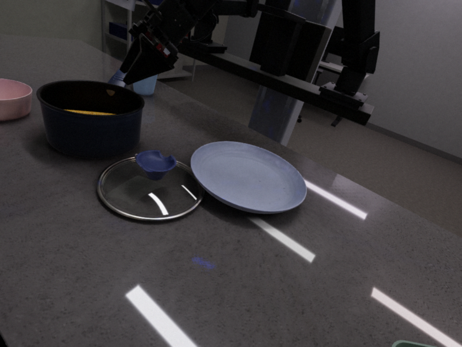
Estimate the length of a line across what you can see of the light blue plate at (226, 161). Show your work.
Real size ≈ 22.3 cm
Edges: (190, 158), (305, 197)
Apparent size = √((305 − 190)² + (197 − 158)²) = 121 px
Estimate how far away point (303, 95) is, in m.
0.735
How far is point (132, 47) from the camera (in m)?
0.446
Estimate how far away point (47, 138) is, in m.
0.447
